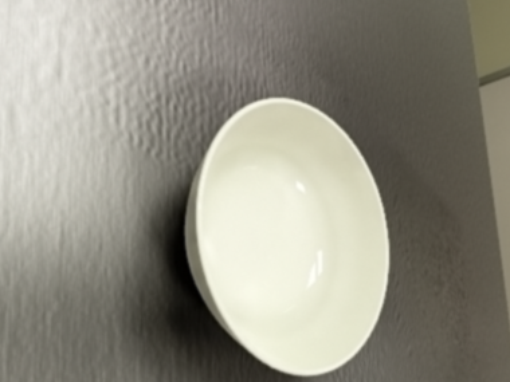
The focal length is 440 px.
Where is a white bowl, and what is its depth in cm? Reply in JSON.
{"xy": [313, 286], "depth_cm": 26.6}
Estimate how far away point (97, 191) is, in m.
0.195
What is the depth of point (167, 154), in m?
0.224
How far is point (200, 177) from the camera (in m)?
0.174
